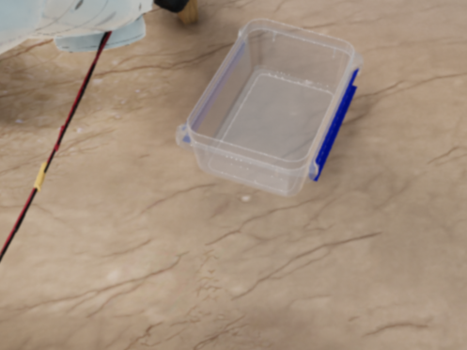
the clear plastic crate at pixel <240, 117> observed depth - 70.6 centimeters.
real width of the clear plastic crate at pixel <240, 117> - 14.0 centimeters.
